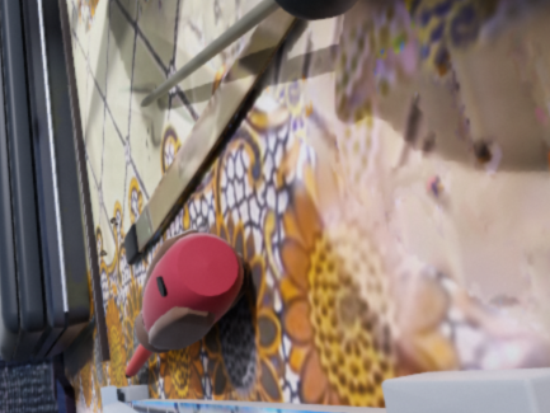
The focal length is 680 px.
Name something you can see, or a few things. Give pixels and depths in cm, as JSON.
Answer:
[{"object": "closed black laptop", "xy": [8, 140], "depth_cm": 52.4}, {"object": "red screwdriver", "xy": [219, 277], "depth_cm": 19.4}, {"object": "long dark strip", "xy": [66, 24], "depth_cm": 52.9}, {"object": "long flat strip", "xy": [197, 136], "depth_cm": 23.7}]

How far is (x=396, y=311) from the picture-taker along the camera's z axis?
13.7 centimetres

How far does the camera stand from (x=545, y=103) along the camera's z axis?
99 mm

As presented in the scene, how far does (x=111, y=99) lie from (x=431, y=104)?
30.0 cm

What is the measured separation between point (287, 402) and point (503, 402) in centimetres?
10.2

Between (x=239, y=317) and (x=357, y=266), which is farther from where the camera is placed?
(x=239, y=317)

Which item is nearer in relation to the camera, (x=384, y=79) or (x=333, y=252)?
(x=384, y=79)

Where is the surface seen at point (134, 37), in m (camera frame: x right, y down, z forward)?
(-0.070, -0.084, 0.330)

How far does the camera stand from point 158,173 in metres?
0.303

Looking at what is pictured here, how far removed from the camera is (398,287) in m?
0.136

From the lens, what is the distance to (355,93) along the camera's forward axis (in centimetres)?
14.6

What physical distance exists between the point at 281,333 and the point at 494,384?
0.098 meters

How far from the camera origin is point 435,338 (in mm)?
127

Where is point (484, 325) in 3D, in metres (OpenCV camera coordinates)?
(0.034, 0.019, 0.115)

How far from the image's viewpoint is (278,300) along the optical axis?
7.47 inches

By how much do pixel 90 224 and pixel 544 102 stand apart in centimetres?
41.0

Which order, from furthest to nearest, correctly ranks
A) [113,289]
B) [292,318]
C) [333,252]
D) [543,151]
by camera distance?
[113,289] → [292,318] → [333,252] → [543,151]

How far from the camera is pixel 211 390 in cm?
25.0
